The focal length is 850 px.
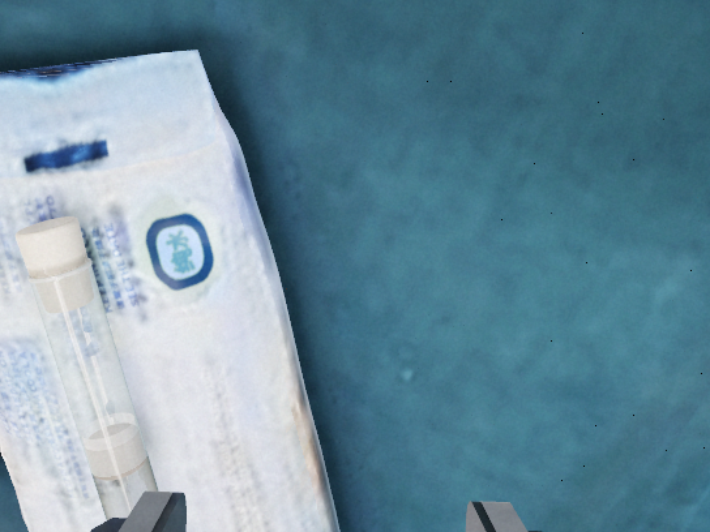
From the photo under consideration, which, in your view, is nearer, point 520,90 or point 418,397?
point 520,90

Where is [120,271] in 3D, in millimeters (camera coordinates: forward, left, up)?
(280, 79, -2)

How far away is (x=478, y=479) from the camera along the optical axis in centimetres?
37.3

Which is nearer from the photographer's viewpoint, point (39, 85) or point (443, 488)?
point (39, 85)

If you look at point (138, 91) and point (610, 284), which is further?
point (610, 284)

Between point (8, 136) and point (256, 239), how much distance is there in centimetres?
9.1

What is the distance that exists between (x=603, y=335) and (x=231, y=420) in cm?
15.9

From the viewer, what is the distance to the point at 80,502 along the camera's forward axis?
304 millimetres

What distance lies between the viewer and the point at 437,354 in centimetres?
35.5

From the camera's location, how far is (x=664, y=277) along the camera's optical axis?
349 millimetres

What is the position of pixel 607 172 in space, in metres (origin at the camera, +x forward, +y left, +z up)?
(0.336, -0.098, 0.036)

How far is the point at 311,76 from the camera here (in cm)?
32.1

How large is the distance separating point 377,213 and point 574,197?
0.08 meters

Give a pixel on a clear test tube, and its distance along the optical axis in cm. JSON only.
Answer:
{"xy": [119, 433], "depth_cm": 27.7}

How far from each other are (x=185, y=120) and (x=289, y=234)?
7.3 centimetres

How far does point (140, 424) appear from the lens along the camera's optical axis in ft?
0.97

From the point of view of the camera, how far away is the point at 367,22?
1.039ft

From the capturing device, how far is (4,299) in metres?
0.28
